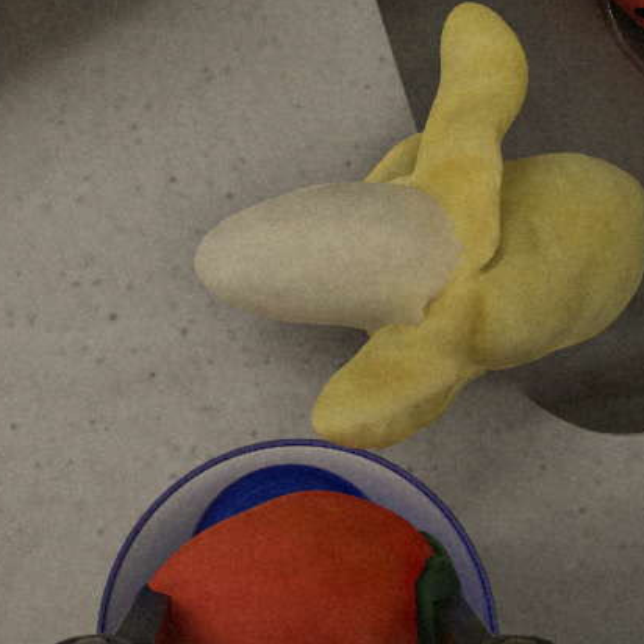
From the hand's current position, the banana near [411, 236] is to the right.
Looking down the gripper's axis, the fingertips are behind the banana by three centimetres.
